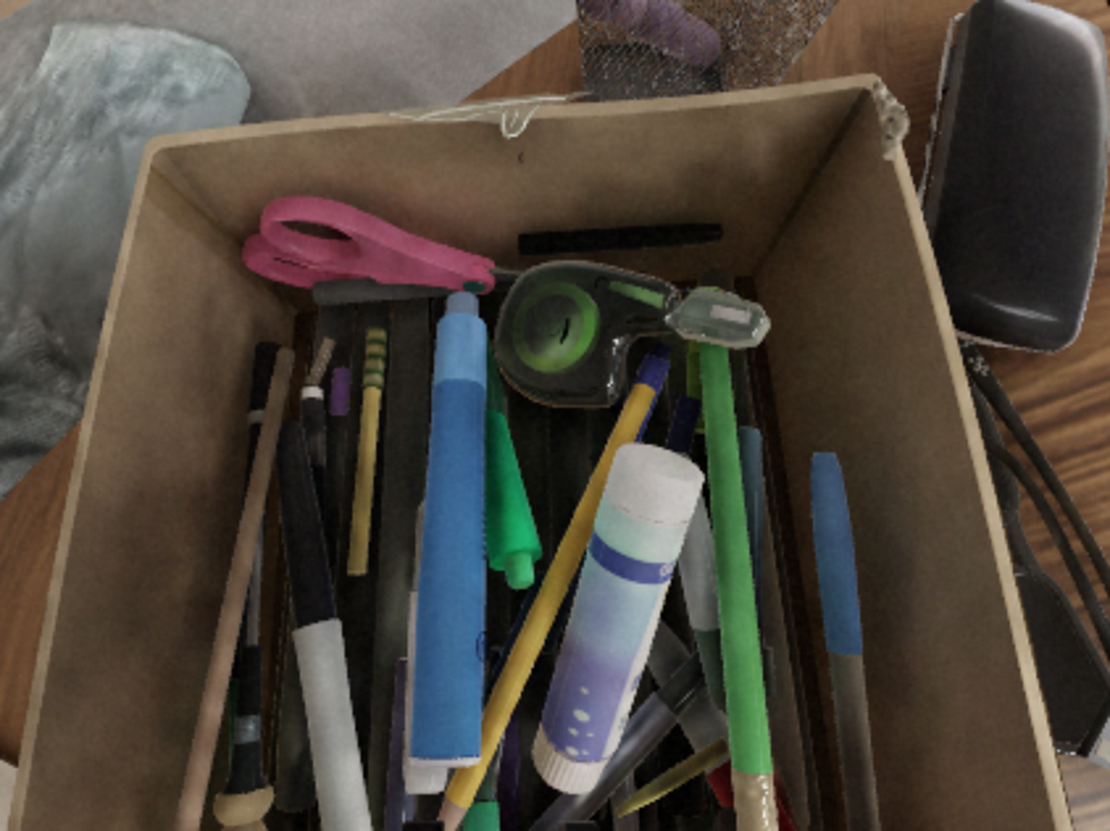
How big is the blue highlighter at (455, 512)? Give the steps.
Physical size ~ 13.0 cm
Edge pixels: (444, 767), (465, 292)
Apparent size = sqrt((465 - 444)**2 + (767 - 292)**2) = 475 px
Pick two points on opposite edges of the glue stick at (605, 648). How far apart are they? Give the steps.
Physical size ~ 2.1 cm
Edge pixels: (565, 636), (646, 661)
Apparent size = sqrt((646 - 565)**2 + (661 - 636)**2) = 85 px
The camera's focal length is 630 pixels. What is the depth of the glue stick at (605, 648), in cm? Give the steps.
Depth = focal length * physical size / apparent size = 630 * 2.1 / 85 = 15.6 cm
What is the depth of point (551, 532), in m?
0.218
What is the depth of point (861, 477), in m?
0.181
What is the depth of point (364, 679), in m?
0.197
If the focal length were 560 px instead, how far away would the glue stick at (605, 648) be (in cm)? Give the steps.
Depth = focal length * physical size / apparent size = 560 * 2.1 / 85 = 13.8 cm
